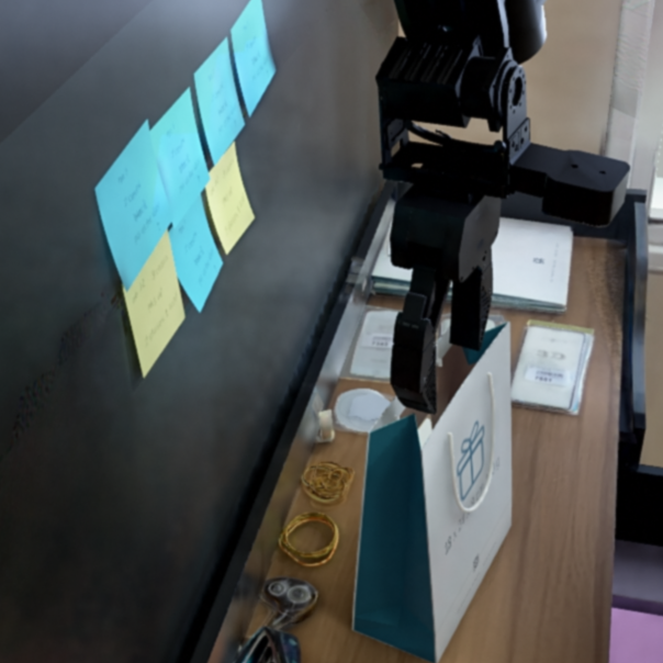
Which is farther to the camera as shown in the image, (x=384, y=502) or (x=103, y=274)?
(x=384, y=502)

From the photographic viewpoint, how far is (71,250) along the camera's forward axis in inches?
25.24

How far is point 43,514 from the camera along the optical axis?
645mm

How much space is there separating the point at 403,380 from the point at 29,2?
1.289 ft

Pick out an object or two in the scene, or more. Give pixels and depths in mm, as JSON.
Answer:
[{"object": "screen protector packet", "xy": [541, 370], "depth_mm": 1273}, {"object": "navy pencil case", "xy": [291, 655], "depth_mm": 943}]

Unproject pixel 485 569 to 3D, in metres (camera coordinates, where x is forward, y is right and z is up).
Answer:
(1.035, 0.144, -0.221)

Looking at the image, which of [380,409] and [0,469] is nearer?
[0,469]

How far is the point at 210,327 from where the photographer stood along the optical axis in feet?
2.965

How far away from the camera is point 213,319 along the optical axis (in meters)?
0.910

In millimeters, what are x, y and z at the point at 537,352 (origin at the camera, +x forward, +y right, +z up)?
(1300, 241, -25)

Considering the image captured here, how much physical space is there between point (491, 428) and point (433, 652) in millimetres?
198

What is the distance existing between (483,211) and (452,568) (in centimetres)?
32.2

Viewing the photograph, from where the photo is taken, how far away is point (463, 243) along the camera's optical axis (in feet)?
2.549

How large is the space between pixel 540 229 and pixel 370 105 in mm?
288

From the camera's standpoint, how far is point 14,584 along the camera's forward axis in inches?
24.43

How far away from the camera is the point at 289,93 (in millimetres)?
1054

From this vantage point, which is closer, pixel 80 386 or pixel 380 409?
pixel 80 386

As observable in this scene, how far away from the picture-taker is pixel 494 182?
0.767 metres
